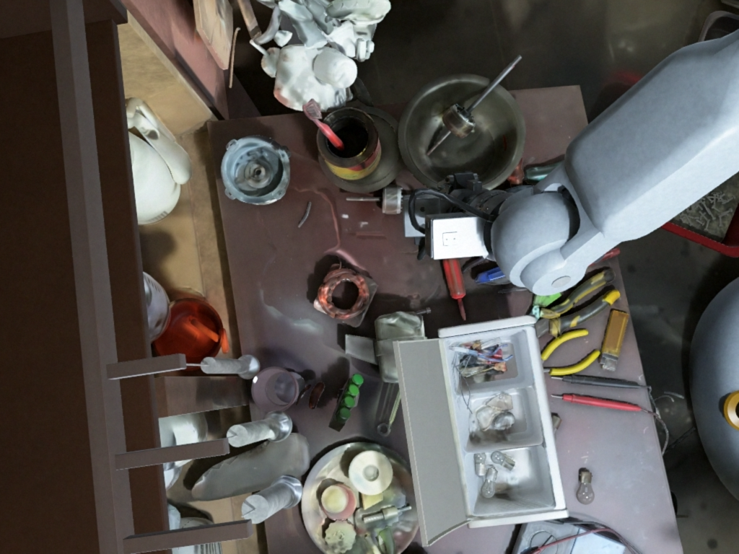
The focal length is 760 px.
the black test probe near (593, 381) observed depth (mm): 1097
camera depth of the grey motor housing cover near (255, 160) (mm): 1143
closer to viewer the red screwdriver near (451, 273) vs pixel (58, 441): pixel (58, 441)
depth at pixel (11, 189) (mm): 846
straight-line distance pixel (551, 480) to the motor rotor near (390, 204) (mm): 443
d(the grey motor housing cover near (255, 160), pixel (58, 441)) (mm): 509
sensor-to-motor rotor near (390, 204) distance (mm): 1122
